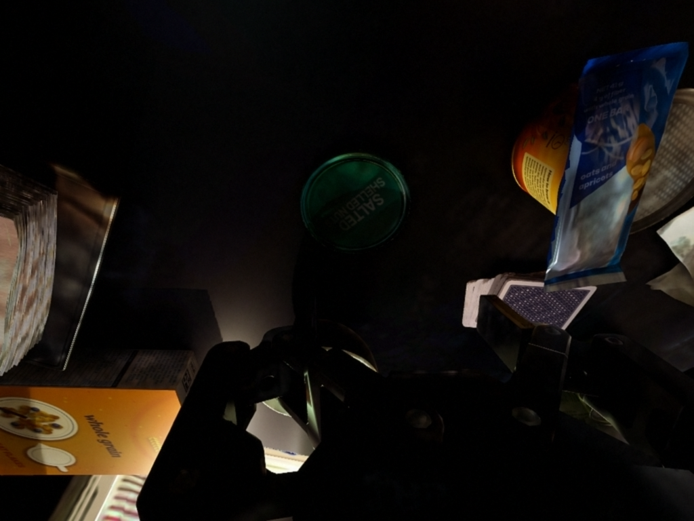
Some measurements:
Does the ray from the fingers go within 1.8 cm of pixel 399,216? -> No
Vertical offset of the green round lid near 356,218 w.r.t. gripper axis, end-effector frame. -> 3.5 cm up
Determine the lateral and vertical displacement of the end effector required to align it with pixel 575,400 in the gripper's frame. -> 26.1 cm to the right, 20.2 cm down
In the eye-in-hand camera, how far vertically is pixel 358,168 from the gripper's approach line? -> 7.3 cm up
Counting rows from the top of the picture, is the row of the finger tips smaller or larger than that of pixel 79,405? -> Smaller
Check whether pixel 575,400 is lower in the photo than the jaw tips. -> Yes
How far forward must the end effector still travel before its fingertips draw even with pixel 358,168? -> 7.5 cm
